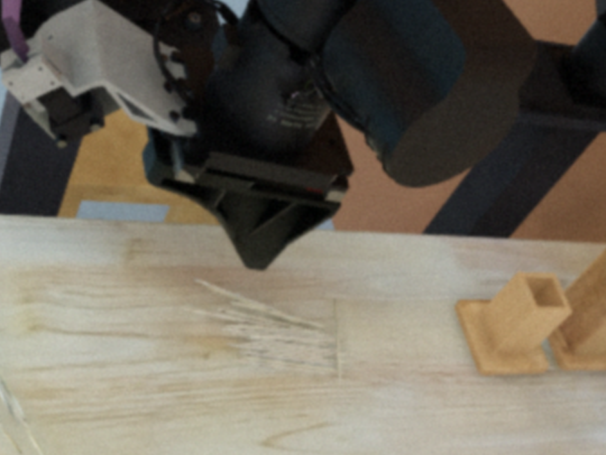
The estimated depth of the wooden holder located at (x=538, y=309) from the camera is 64cm.
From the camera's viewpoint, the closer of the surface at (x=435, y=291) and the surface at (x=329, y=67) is the surface at (x=329, y=67).
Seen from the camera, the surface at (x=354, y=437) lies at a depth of 60cm.
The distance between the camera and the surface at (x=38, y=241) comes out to 61cm.
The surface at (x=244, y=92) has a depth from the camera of 45cm.
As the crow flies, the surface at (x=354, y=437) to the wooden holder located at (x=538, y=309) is 14cm.
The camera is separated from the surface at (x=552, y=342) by 71cm.
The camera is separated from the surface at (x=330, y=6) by 42cm.
